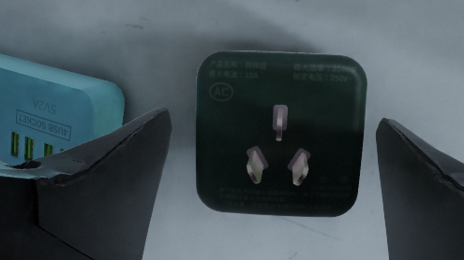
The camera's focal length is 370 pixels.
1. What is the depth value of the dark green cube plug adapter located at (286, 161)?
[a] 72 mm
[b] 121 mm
b
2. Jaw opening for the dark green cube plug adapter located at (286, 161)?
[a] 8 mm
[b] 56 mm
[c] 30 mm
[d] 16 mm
b
